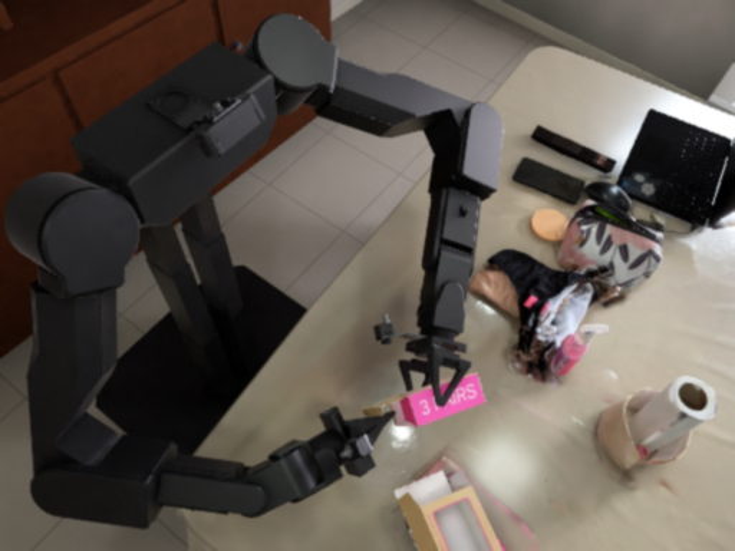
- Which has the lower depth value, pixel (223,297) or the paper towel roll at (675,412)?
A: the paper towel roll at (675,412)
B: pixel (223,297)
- A
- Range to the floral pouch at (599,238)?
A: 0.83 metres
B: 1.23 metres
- B
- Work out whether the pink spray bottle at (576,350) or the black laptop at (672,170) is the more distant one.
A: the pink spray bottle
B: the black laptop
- B
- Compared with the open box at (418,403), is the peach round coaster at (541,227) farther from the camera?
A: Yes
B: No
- A
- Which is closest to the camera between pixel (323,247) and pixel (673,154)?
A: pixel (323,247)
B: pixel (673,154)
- B
